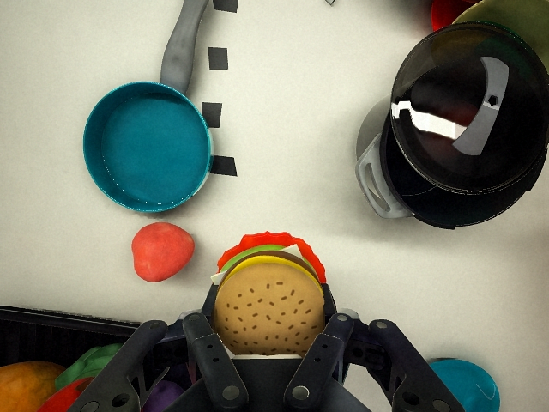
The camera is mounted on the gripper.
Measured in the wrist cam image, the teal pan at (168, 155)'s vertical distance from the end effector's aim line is 3 inches up.
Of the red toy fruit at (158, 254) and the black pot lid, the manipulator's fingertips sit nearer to the red toy fruit.
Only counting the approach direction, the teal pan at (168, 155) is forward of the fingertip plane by 4 inches.
